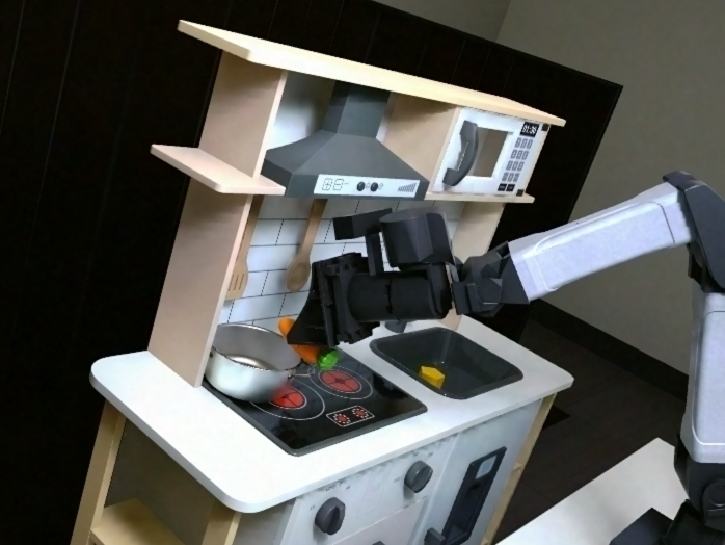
> Note to self: check how much farther the wooden spoon @ 293,279 is from the camera than the silver pot @ 262,374.
1) 1.5 inches
2) 0.7 inches
3) 6.3 inches
4) 3.1 inches
3
> dist the wooden spoon @ 293,279 to the silver pot @ 262,374?
1) 7.7 inches
2) 14.5 inches
3) 27.2 inches
1
> Which is nearer in depth, the spot at pixel 182,417 or the microwave @ 497,158?
1) the microwave @ 497,158
2) the spot at pixel 182,417
2
> Camera-to-oven knob @ 411,477 range?
1) 23.8 inches
2) 41.6 inches
3) 72.7 inches
4) 127.0 inches
2
> Find the distance between the spot at pixel 431,404 and the camera.
1) 71.7 inches
2) 44.5 inches
3) 27.6 inches
2
> Given the spot at pixel 551,76 and the spot at pixel 253,152, return the one farther from the camera.
1) the spot at pixel 253,152
2) the spot at pixel 551,76
2
> Less than 25 inches between the lens and the spot at pixel 309,118?
1) No
2) Yes
1
> For the log: distance between the oven knob @ 411,477 and the spot at pixel 182,417?
1) 9.1 inches
2) 17.9 inches
3) 25.2 inches
4) 12.7 inches
4
